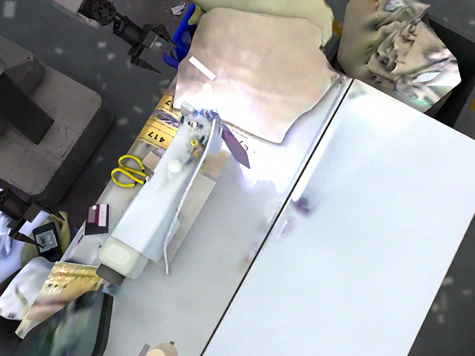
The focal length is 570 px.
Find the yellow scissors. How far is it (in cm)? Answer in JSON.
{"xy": [118, 183], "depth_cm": 177.8}
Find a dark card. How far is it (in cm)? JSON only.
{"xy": [94, 213], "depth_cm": 176.3}
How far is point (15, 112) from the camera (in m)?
2.087
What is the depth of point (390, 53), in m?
2.073
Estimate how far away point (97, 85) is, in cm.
264.8
